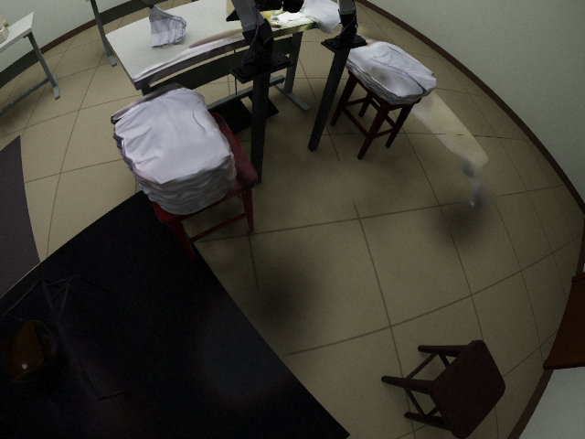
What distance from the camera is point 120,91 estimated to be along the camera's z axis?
1683mm

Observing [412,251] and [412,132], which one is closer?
[412,251]

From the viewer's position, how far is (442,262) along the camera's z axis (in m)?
1.446

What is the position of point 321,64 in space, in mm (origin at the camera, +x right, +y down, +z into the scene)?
(240, -1291, 2062)

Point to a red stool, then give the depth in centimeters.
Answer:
(246, 184), 93.4 centimeters

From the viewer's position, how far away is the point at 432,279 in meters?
1.394

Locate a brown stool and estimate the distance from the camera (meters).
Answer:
(347,91), 1.460 meters

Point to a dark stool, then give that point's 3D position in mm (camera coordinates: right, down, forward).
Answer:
(464,385), at (626, 602, 746)

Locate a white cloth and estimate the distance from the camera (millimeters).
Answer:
(166, 28), 820 millimeters

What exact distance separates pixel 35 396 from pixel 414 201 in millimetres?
2488

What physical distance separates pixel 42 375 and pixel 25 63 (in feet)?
7.574

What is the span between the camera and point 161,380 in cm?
100.5

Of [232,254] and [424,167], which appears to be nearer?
[232,254]

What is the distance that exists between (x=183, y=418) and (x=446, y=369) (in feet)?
3.623

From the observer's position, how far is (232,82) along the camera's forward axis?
182.4 centimetres

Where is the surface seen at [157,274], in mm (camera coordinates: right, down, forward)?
(-646, 265, 1208)

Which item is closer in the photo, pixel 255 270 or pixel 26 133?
pixel 255 270

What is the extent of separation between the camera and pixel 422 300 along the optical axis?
52.59 inches

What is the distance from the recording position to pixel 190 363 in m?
1.064

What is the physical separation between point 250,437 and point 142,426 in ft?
1.666

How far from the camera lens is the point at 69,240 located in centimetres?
118.7
